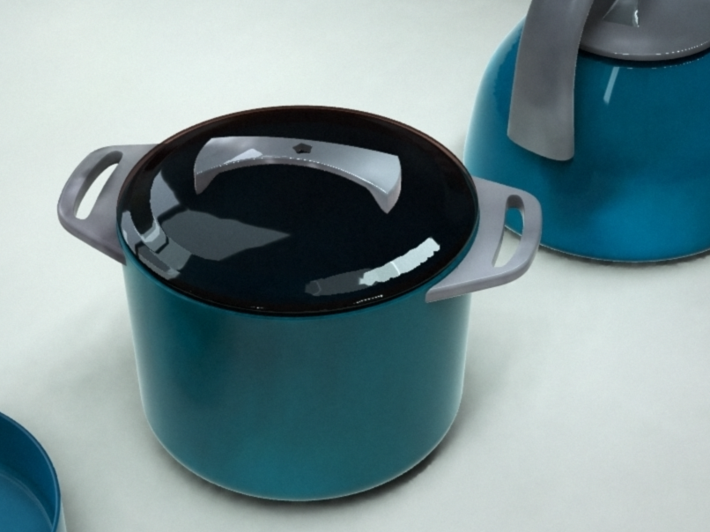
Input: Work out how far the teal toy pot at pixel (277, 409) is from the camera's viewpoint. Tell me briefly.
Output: About 503 millimetres from the camera.
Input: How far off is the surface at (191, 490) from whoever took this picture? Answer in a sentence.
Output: That's 541 millimetres.
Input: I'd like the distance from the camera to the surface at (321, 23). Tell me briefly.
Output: Roughly 788 millimetres from the viewpoint.
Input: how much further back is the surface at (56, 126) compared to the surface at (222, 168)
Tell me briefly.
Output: Roughly 204 millimetres farther from the camera.
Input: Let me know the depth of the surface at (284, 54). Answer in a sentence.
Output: Its depth is about 765 millimetres.
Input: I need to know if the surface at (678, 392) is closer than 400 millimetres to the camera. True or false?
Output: false
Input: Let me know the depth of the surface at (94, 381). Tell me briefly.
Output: Depth: 583 millimetres.
